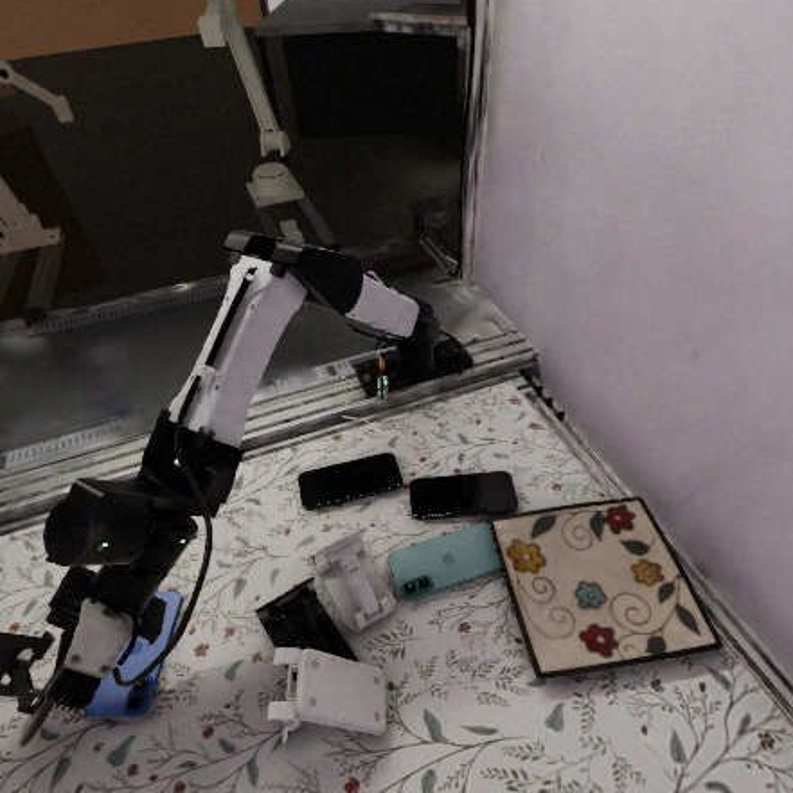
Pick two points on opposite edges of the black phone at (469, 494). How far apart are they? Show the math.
Actual size ≈ 14.7 cm
Edge pixels: (410, 500), (514, 490)
Apparent size = sqrt((514 - 410)^2 + (500 - 490)^2) = 104 px
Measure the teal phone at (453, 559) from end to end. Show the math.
Actual size ≈ 13.7 cm
Edge pixels: (394, 579), (494, 546)
Apparent size = sqrt((494 - 394)^2 + (579 - 546)^2) = 105 px
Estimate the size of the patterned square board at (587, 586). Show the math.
Actual size ≈ 21.5 cm
Edge pixels: (510, 601), (682, 569)
Apparent size = sqrt((682 - 510)^2 + (601 - 569)^2) = 175 px
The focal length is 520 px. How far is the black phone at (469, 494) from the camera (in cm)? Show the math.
Depth = focal length * actual size / apparent size = 520 * 14.7 / 104 = 73.5 cm
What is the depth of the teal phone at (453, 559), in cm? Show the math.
Depth = focal length * actual size / apparent size = 520 * 13.7 / 105 = 67.8 cm
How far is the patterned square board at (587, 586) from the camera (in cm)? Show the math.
Depth = focal length * actual size / apparent size = 520 * 21.5 / 175 = 63.9 cm
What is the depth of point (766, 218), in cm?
48.4
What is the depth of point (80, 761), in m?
0.546
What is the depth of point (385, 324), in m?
0.730
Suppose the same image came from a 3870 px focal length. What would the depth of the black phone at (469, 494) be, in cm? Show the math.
Depth = focal length * actual size / apparent size = 3870 * 14.7 / 104 = 547.0 cm
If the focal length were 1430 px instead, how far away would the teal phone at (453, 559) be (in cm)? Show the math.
Depth = focal length * actual size / apparent size = 1430 * 13.7 / 105 = 186.6 cm
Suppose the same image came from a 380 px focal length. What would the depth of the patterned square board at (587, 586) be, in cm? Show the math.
Depth = focal length * actual size / apparent size = 380 * 21.5 / 175 = 46.7 cm
